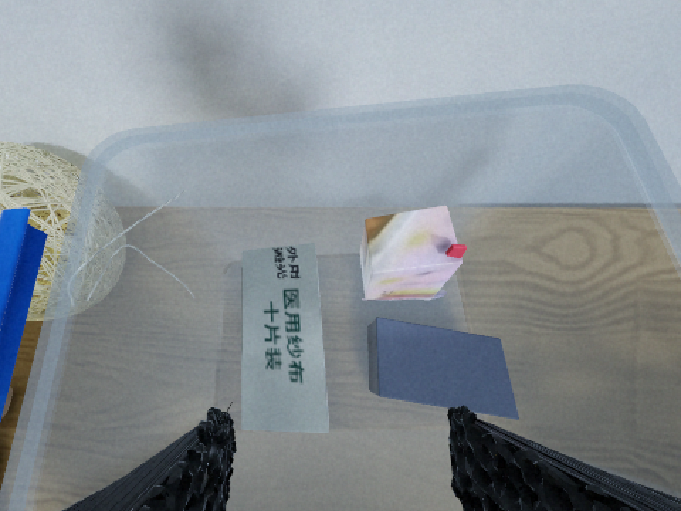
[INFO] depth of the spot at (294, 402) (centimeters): 16.5
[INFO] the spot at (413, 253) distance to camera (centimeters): 19.4
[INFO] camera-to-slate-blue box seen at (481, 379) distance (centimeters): 19.1
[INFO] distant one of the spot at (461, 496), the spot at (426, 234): spot at (426, 234)
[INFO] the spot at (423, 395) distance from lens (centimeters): 18.6
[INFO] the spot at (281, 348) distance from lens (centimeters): 17.5
